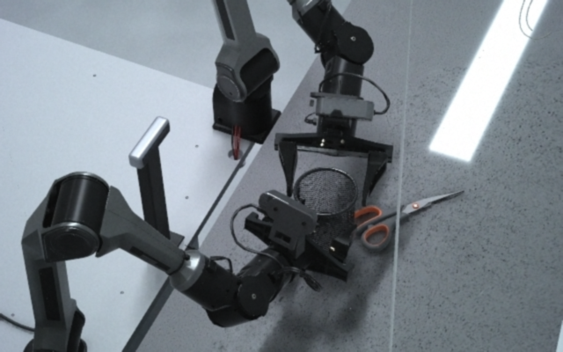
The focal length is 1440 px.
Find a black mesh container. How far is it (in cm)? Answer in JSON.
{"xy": [340, 224], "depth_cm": 207.3}
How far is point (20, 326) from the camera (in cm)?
215.8
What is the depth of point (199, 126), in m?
2.429
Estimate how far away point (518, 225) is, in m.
2.142
